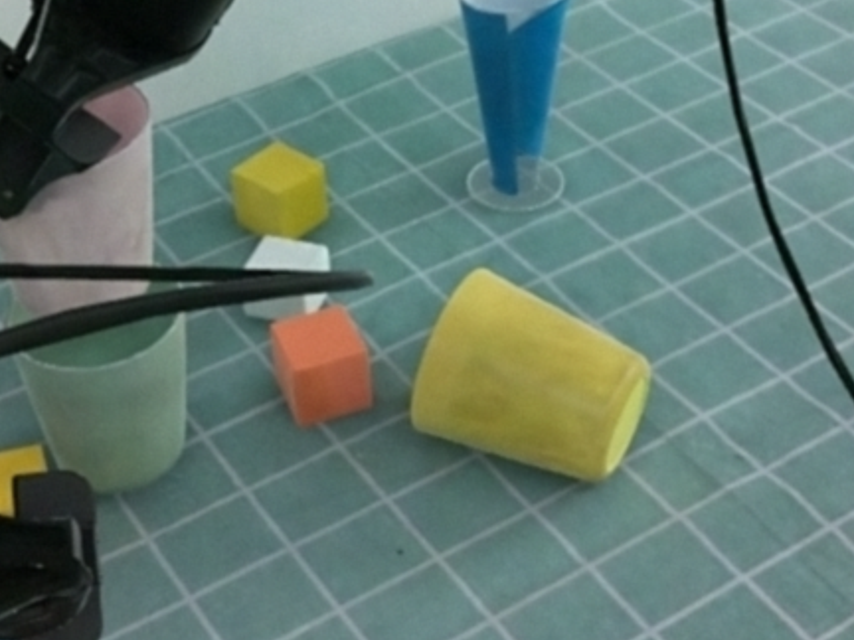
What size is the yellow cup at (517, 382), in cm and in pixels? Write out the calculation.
Actual span ≈ 9.8 cm
Endpoints: (429, 338), (630, 438)
Span in pixels = √((630 − 429)² + (438 − 338)²) = 225 px
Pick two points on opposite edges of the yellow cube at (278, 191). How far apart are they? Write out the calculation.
Actual span ≈ 4.8 cm
Endpoints: (233, 196), (326, 187)
Span in pixels = √((326 − 233)² + (196 − 187)²) = 93 px
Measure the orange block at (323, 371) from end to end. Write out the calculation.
Actual span ≈ 4.8 cm
Endpoints: (306, 314), (337, 416)
Span in pixels = √((337 − 306)² + (416 − 314)²) = 107 px
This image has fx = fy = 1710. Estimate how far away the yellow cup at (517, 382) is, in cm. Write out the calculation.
Depth = focal length × actual span ÷ span in pixels = 1710 × 9.8 ÷ 225 = 74.5 cm
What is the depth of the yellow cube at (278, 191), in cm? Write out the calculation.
Depth = focal length × actual span ÷ span in pixels = 1710 × 4.8 ÷ 93 = 88.3 cm
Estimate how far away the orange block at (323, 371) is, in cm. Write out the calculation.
Depth = focal length × actual span ÷ span in pixels = 1710 × 4.8 ÷ 107 = 76.7 cm
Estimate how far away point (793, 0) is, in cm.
105.3
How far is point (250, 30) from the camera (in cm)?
99.2
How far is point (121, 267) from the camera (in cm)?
47.1
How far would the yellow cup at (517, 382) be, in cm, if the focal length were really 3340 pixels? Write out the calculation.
Depth = focal length × actual span ÷ span in pixels = 3340 × 9.8 ÷ 225 = 145.5 cm
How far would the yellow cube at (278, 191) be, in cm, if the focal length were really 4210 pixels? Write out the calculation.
Depth = focal length × actual span ÷ span in pixels = 4210 × 4.8 ÷ 93 = 217.3 cm
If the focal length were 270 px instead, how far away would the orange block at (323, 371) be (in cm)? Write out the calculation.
Depth = focal length × actual span ÷ span in pixels = 270 × 4.8 ÷ 107 = 12.1 cm
